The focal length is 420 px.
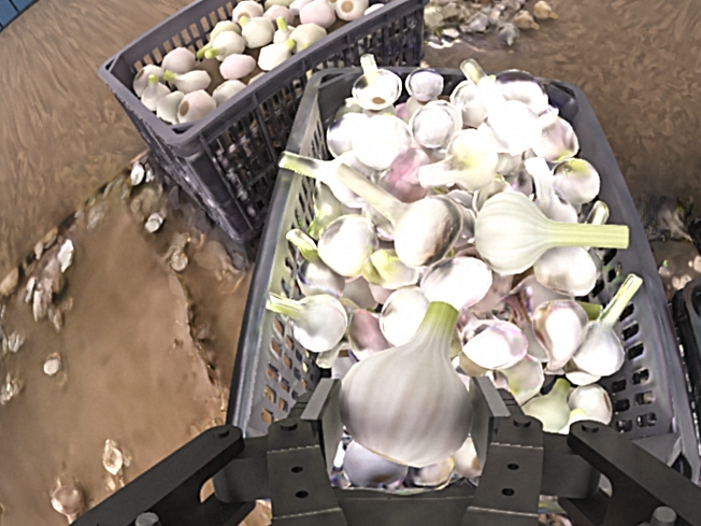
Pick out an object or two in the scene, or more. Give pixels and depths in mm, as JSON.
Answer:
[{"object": "white garlic bulb", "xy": [408, 398], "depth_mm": 119}, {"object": "peeled garlic bulb", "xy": [500, 233], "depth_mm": 260}]

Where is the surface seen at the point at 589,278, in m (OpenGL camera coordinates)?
(0.169, -0.007, -0.262)

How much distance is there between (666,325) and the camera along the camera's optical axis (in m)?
0.225

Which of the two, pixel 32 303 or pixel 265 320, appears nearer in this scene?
pixel 265 320

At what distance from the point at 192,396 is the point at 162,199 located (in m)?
0.343

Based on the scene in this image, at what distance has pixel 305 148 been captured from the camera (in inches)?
14.98

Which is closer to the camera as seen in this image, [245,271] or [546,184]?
[546,184]

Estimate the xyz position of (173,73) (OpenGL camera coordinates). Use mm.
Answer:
(-262, 281, -538)

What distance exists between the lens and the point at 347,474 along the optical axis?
0.240 metres

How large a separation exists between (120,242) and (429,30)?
0.740m

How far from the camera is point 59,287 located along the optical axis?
63.0 centimetres

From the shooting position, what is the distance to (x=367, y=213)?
0.325 m

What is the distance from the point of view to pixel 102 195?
70.0cm

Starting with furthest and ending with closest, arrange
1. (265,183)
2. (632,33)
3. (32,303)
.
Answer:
(632,33)
(32,303)
(265,183)

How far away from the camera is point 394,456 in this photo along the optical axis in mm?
122

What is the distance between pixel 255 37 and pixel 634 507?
668 mm

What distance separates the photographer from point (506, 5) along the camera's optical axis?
2.752ft

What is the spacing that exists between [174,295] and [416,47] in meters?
0.531
